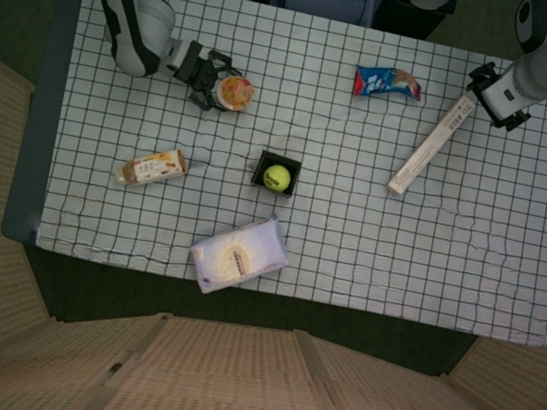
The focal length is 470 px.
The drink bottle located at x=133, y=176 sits 1.15 meters from the camera.
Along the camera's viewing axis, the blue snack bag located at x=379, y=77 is 1.21 meters out.
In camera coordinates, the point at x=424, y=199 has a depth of 1.25 meters.
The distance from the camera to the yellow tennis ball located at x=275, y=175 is 1.16 meters.
